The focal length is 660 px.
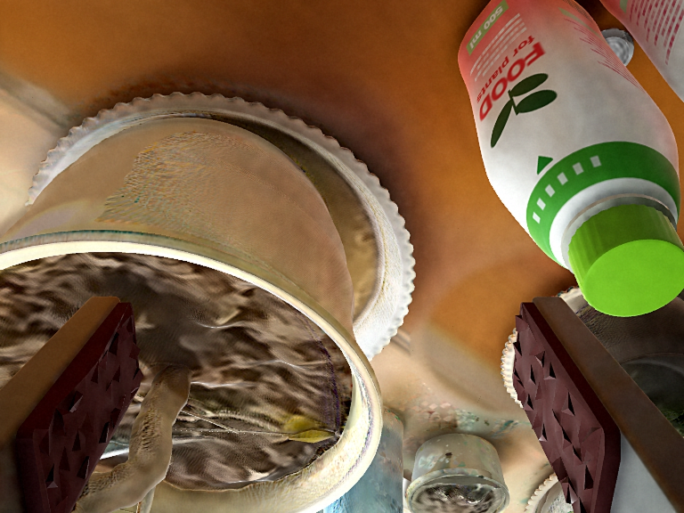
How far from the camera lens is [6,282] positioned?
0.29 m

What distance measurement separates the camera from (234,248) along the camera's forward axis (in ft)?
0.86

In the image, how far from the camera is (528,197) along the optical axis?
0.22 meters

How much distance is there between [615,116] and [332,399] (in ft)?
0.61

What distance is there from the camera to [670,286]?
0.635ft

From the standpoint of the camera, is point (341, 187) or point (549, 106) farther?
point (341, 187)

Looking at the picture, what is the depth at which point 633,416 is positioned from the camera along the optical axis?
0.266 feet

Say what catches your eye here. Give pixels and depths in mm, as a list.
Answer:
- small round disc (629, 41): 334 mm

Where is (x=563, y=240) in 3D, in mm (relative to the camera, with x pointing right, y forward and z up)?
(69, 207, 5)

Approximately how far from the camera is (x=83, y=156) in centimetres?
35.3

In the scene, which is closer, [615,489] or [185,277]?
[615,489]

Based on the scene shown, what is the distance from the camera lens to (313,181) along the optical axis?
1.285 ft

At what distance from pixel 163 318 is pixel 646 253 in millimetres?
206

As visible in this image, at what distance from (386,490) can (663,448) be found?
0.42 metres

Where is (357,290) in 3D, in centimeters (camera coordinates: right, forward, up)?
(1.0, 44.5, -2.3)

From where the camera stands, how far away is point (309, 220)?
32.3 cm

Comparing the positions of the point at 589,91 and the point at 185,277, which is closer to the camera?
the point at 589,91
